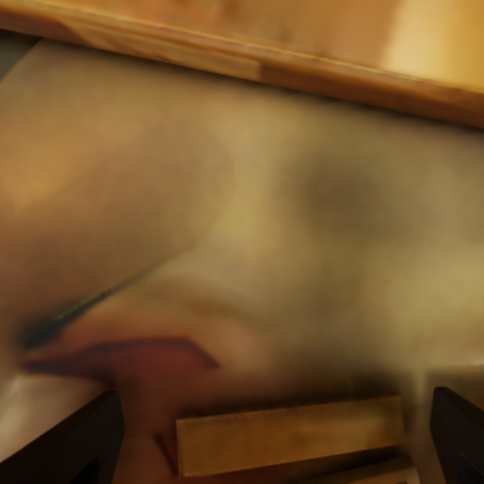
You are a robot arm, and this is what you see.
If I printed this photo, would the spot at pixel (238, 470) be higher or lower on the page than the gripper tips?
lower
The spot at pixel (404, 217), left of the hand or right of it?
right
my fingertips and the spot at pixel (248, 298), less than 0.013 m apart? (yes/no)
no
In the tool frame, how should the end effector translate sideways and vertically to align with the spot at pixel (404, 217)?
right by 3.5 cm, up by 4.6 cm
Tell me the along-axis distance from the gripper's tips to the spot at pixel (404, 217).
about 1.9 cm
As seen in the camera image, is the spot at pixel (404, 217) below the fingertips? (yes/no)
no
